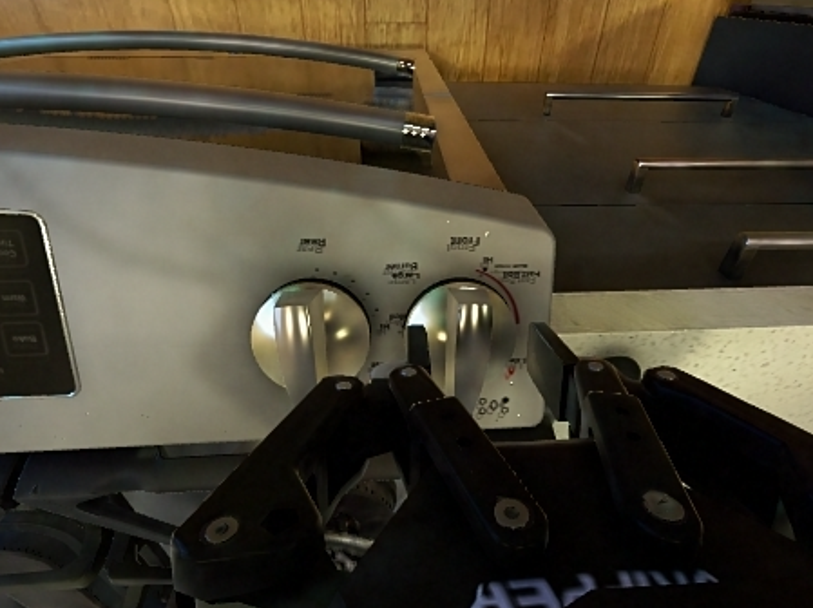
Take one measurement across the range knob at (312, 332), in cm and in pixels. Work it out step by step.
Real size ≈ 5.3 cm
Opposite edges: (257, 361), (363, 307)
Size in pixels = √((363 - 257)² + (361 - 307)²) = 119 px
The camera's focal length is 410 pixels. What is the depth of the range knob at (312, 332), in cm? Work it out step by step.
Distance from the camera = focal length × real size / size in pixels = 410 × 5.3 / 119 = 18.3 cm
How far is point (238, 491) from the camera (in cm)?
7.7
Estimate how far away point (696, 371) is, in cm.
25.5
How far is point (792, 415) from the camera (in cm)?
29.0
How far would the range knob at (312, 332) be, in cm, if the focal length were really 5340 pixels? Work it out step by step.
Distance from the camera = focal length × real size / size in pixels = 5340 × 5.3 / 119 = 237.8 cm
